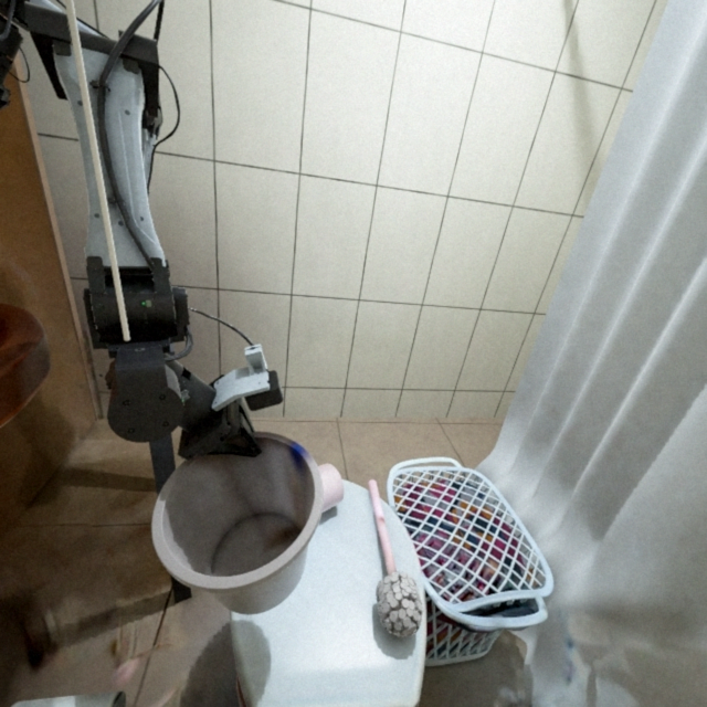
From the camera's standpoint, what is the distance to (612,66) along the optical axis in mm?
1294

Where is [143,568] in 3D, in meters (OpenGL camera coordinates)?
(-0.621, -0.634, -1.011)

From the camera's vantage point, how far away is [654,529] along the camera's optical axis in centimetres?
68.9

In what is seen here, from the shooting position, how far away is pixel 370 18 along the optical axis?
3.640 ft

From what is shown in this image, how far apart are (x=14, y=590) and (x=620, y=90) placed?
102.21 inches

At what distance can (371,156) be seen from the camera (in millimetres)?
1287

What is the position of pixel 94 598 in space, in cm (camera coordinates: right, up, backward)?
(-70.1, -66.3, -92.7)

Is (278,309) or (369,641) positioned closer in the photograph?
(369,641)

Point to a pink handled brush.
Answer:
[400,607]

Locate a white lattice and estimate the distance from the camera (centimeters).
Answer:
[502, 622], 69.2 centimeters

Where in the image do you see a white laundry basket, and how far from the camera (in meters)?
(452, 657), 0.879 meters

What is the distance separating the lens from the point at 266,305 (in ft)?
4.823

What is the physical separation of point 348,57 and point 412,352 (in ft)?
3.858

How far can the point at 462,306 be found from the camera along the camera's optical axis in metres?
1.638

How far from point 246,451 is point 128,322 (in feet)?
0.726

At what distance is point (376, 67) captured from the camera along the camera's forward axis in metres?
1.170

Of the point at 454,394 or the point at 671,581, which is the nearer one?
the point at 671,581

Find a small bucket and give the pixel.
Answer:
(199, 520)

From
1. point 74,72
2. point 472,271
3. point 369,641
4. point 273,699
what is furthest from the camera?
point 472,271

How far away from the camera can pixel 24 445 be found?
3.632 ft

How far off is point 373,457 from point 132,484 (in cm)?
95.9
